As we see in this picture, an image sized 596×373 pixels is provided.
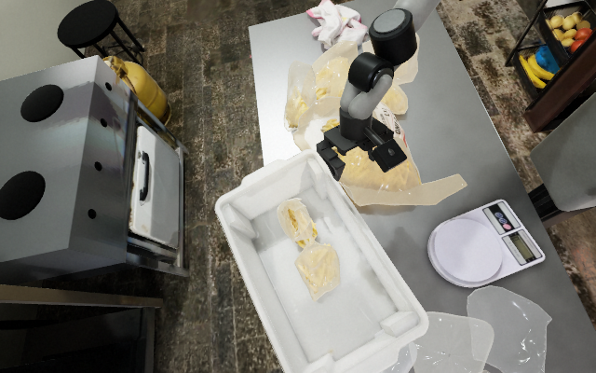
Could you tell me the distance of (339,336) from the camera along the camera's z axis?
0.68 metres

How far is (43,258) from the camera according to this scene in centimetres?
97.7

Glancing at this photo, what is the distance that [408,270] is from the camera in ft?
2.35

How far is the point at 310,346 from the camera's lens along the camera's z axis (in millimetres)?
684

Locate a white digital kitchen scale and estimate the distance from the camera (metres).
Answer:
(495,235), 0.696 metres

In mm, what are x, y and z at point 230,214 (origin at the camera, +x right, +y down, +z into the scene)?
(-154, 65, 688)

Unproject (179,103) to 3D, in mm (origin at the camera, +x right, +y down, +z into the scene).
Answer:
(-863, -606, 2195)

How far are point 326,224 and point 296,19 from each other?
30.88 inches

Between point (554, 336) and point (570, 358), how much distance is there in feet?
0.14

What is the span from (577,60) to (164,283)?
2.29 m

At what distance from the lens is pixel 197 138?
80.45 inches

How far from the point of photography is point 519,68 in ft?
5.82

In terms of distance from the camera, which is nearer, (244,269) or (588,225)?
(244,269)

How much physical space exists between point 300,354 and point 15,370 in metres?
1.21

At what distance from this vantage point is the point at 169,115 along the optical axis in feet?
7.09

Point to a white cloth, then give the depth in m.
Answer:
(342,20), 1.014 m

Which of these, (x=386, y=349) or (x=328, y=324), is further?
(x=328, y=324)

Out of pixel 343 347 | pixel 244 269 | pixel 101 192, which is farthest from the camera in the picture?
pixel 101 192

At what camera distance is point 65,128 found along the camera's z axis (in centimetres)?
112.8
